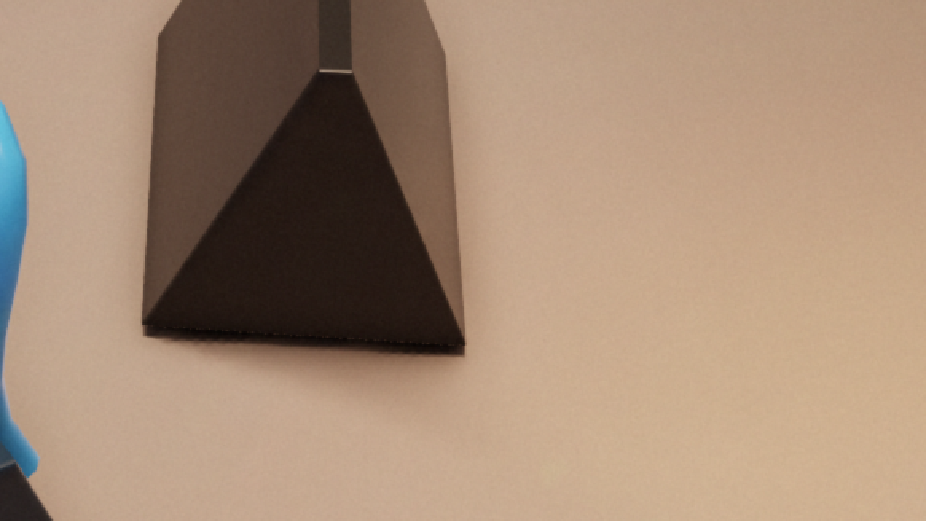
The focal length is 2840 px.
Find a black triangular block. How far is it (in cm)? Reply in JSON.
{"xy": [300, 152], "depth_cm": 26.3}
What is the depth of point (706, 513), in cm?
26.5
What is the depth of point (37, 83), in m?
0.310
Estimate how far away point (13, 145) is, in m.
0.222
